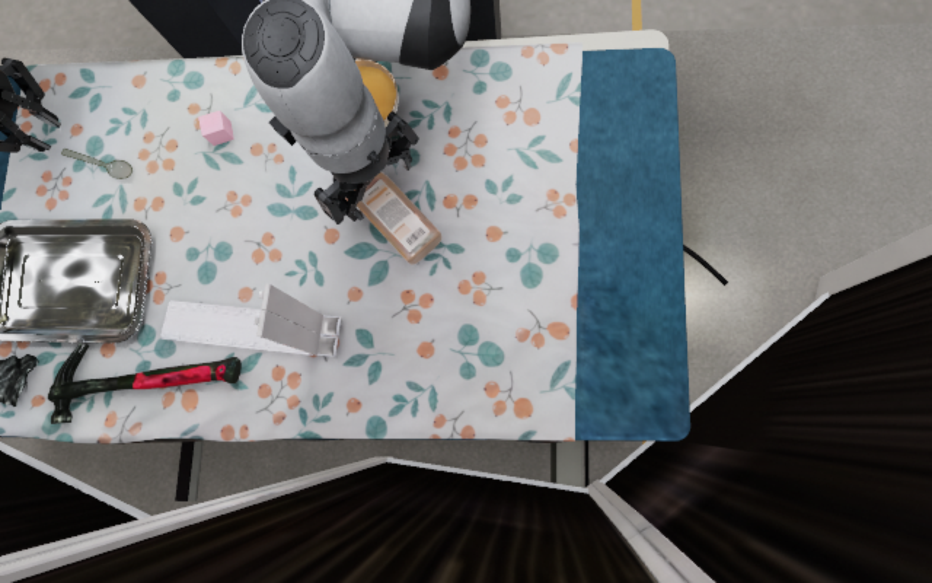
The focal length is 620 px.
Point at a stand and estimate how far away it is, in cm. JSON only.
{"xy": [267, 331], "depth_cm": 68.5}
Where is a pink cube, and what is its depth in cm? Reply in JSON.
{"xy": [214, 127], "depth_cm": 94.1}
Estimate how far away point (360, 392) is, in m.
0.878
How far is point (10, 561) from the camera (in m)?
0.432
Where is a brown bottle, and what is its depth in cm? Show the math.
Position in the image: (388, 213)
Endpoints: (381, 233), (413, 204)
Size in the image = sqrt((413 - 381)**2 + (233 - 204)**2) = 43 px
Actual size ~ 6.2 cm
Distance = focal length * actual size / size in the image = 620 * 6.2 / 43 = 89.4 cm
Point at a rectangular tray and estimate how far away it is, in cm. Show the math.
Position in the image: (95, 277)
Endpoints: (75, 218), (75, 342)
Size in the image = 342 - 218 = 124 px
Actual size ~ 19.2 cm
Distance = focal length * actual size / size in the image = 620 * 19.2 / 124 = 96.0 cm
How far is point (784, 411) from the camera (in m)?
0.922
